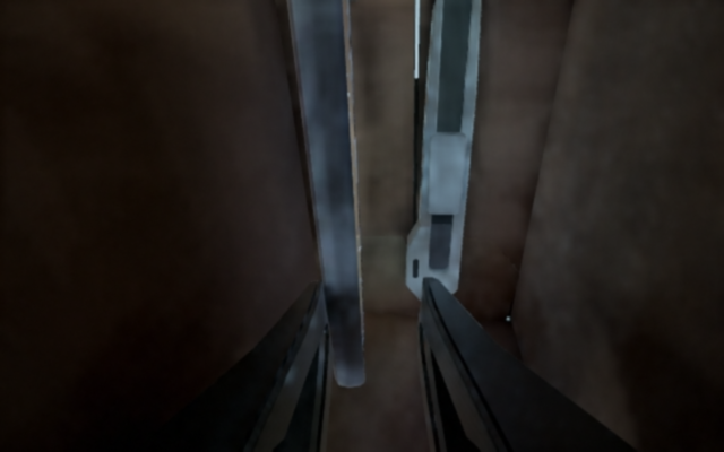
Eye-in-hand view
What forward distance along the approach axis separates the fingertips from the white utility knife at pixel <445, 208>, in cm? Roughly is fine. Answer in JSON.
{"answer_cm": 5}
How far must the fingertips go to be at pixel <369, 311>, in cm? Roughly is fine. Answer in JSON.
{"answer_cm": 10}
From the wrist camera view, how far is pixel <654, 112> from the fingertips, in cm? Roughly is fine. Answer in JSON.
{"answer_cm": 8}
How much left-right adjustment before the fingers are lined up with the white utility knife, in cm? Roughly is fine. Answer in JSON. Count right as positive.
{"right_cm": 3}
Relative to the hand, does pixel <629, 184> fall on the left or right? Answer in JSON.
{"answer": "right"}
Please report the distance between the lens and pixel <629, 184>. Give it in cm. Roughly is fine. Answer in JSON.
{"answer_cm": 9}
